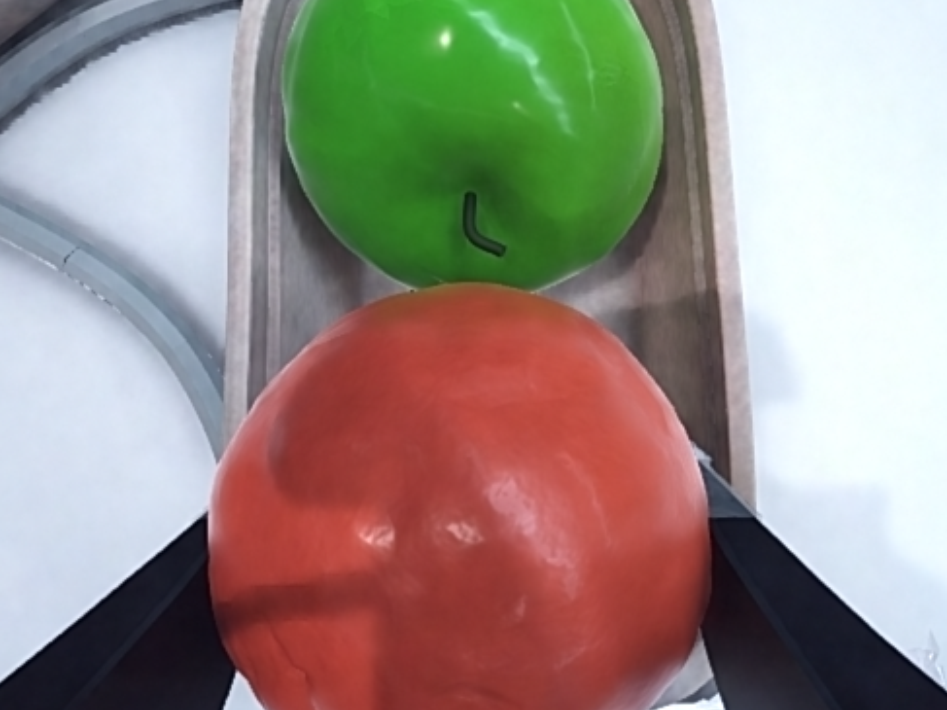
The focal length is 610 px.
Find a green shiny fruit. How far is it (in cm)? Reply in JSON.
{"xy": [475, 109], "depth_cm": 10.4}
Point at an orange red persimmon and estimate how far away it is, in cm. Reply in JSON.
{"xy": [393, 600], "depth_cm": 6.6}
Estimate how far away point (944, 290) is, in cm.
18.1
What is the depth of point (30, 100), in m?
0.183
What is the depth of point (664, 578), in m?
0.077
